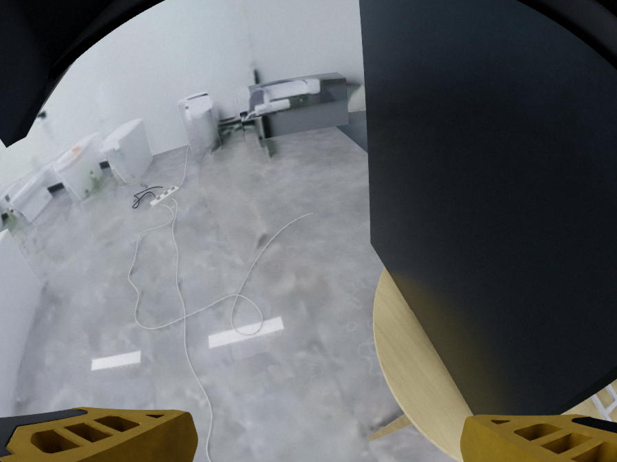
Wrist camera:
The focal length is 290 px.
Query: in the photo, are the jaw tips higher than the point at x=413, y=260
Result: no
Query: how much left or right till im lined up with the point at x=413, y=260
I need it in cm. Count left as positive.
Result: -9.9
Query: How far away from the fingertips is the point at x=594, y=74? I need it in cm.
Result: 18.6
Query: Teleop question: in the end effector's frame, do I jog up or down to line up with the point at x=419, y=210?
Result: up
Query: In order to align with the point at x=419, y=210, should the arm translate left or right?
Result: right
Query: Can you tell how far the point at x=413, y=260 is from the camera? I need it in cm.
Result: 37.5
